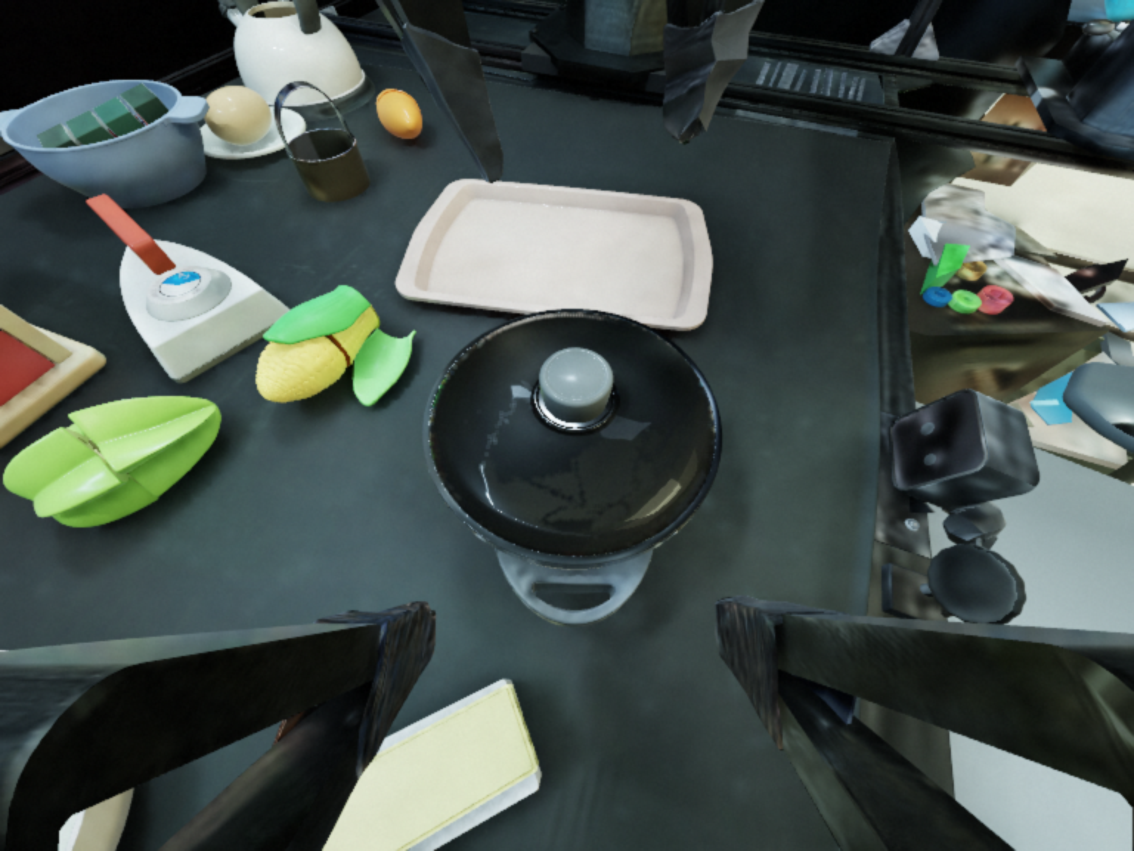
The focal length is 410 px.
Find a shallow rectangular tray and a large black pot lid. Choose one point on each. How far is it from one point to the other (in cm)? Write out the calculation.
Shallow rectangular tray: pixel (480, 247), depth: about 32.6 cm
Large black pot lid: pixel (631, 411), depth: about 16.0 cm
Gap across the image: about 16.3 cm
Depth gap = 32.6 - 16.0 = 16.6 cm
Total distance = sqrt(gap across the image^2 + depth gap^2) = sqrt(16.3^2 + 16.6^2) = 23.3 cm
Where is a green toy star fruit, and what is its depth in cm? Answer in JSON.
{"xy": [71, 480], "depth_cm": 18.5}
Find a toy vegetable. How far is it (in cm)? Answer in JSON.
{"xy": [369, 384], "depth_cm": 25.2}
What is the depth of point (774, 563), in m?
0.20
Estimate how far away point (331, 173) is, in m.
0.34
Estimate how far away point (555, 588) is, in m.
0.16
